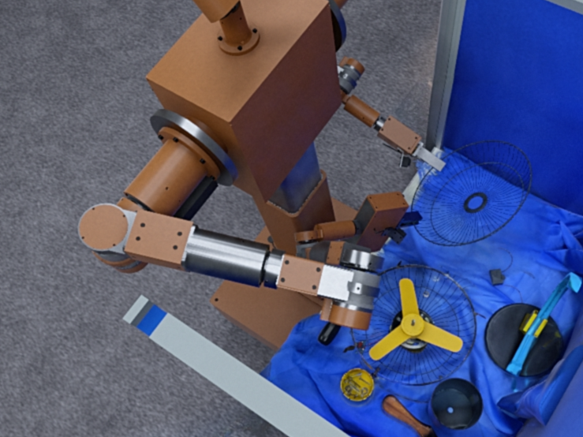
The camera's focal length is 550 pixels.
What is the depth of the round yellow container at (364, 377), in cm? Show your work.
Real size ≈ 7.3 cm
Opposite edges: (356, 368), (356, 400)
Apparent size = 400 - 368 = 32 px
Depth = focal length × real size / apparent size = 550 × 7.3 / 32 = 125.5 cm
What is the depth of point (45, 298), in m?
2.246
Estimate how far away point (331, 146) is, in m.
2.382
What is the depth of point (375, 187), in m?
2.294
